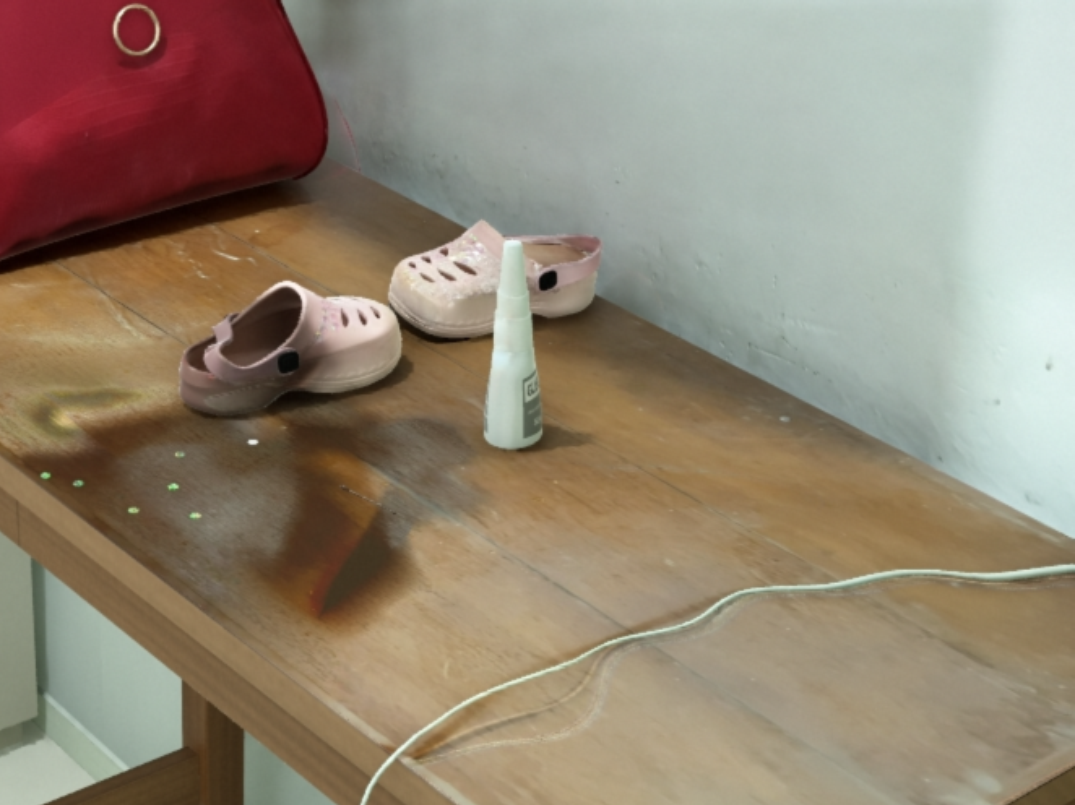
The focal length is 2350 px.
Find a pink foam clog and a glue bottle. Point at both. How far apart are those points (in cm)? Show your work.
Pink foam clog: pixel (281, 344), depth ≈ 154.1 cm
Glue bottle: pixel (515, 367), depth ≈ 142.7 cm
Difference in the image plane ≈ 15.1 cm
Depth difference = 154.1 - 142.7 = 11.4 cm
Distance = sqrt(difference in the image plane^2 + depth difference^2) = sqrt(15.1^2 + 11.4^2) = 18.9 cm
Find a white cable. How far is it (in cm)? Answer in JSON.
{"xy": [994, 578], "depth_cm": 133.5}
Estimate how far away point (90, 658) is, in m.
2.563
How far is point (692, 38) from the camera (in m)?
1.566
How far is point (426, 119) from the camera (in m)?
1.823
